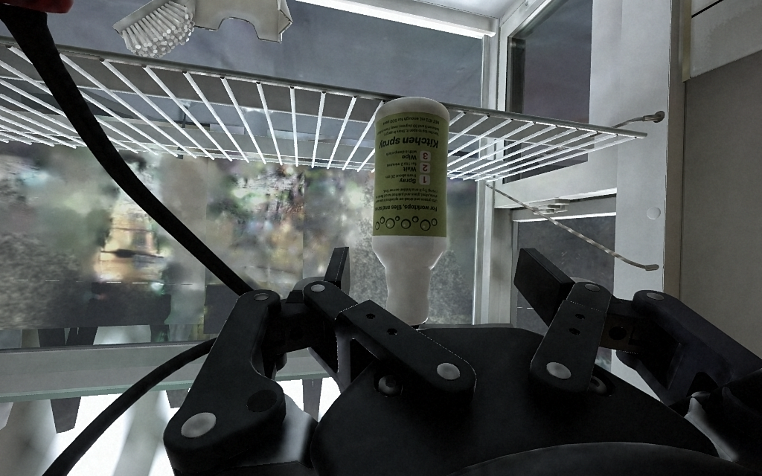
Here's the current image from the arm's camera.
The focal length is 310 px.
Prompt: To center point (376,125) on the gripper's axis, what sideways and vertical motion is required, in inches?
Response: 1.1 in left and 2.5 in up

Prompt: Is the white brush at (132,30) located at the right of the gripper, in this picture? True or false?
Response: false

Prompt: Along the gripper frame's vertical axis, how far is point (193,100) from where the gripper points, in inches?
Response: 3.4 in up

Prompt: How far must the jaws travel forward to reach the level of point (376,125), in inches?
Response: roughly 5.3 in

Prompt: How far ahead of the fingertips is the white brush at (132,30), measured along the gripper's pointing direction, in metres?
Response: roughly 0.228 m

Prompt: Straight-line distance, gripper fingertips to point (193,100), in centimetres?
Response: roughly 26.0 cm

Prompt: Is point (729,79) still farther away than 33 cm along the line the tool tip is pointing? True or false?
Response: false

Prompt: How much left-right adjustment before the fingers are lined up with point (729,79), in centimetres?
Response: 29.7 cm right

